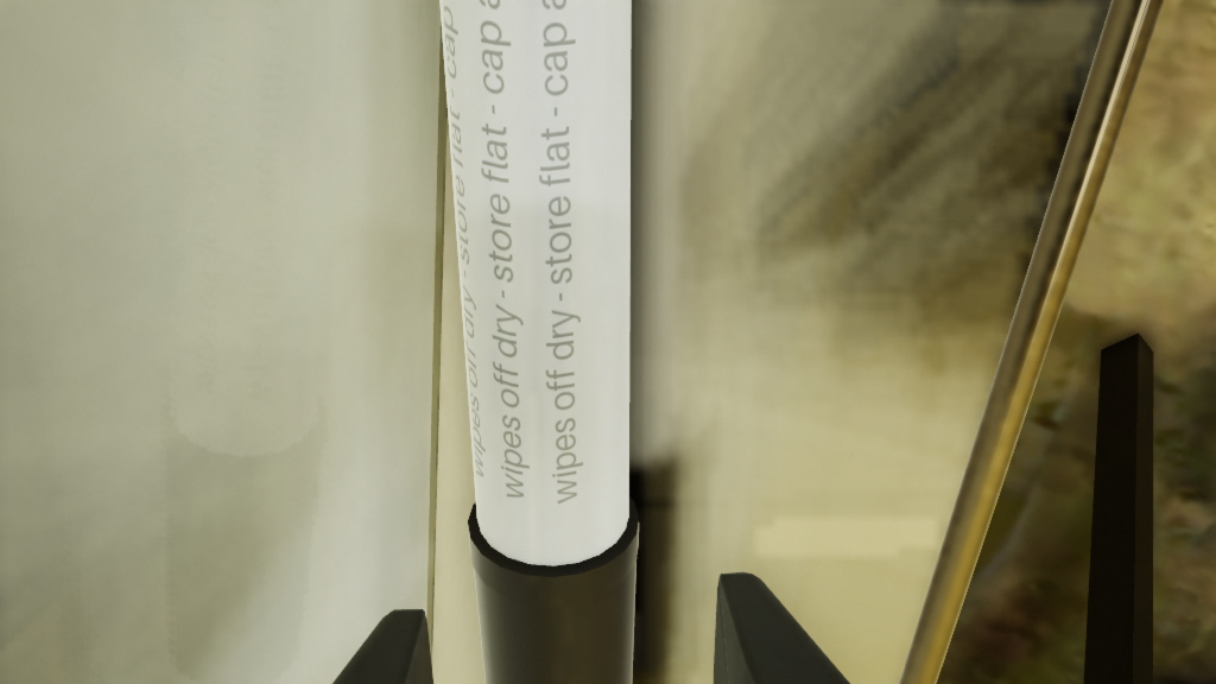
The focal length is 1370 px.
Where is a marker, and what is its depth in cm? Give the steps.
Position in the image: (529, 449)
Opposite edges: (459, 283), (630, 283)
Span in the image = 630 - 459 = 171 px
Physical span ≈ 1.5 cm
Distance = focal length × physical span / span in the image = 1370 × 1.5 / 171 = 12.0 cm
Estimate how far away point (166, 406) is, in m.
0.103
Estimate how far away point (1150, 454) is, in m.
0.903
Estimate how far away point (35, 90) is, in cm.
8.0
